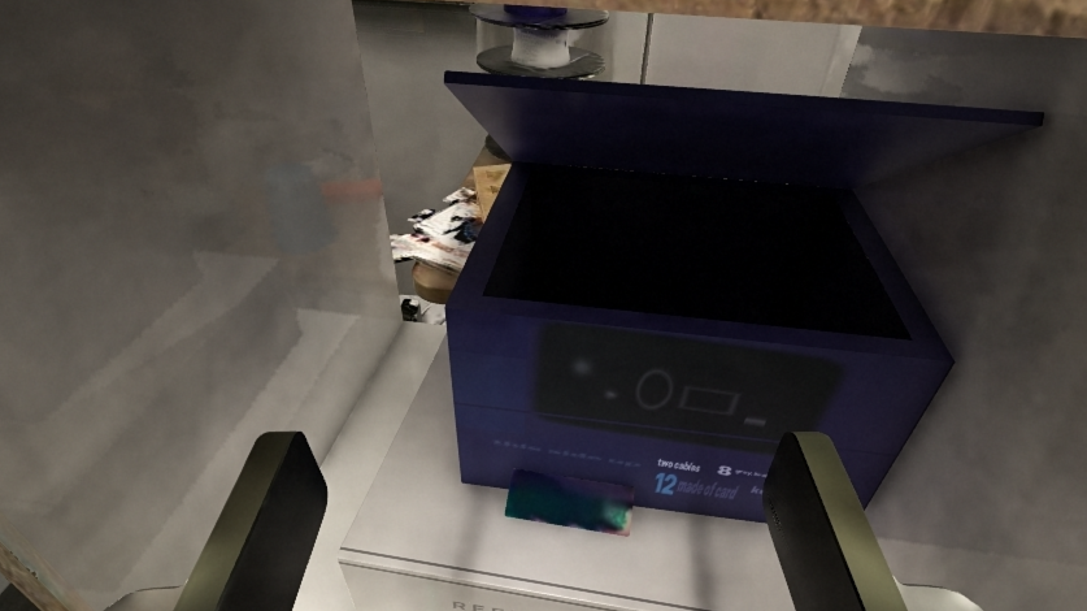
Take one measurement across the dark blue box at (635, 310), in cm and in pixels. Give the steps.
True size ≈ 17.7 cm
Endpoints: (449, 297), (936, 331)
Size in the image = sqrt((936 - 449)^2 + (331 - 297)^2) = 488 px
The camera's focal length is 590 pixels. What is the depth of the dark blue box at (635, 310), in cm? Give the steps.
Depth = focal length * true size / size in the image = 590 * 17.7 / 488 = 21.4 cm
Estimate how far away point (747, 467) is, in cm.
24.2
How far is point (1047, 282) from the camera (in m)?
0.160
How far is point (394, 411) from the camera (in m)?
0.406
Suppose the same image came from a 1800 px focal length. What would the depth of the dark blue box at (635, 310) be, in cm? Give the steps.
Depth = focal length * true size / size in the image = 1800 * 17.7 / 488 = 65.3 cm
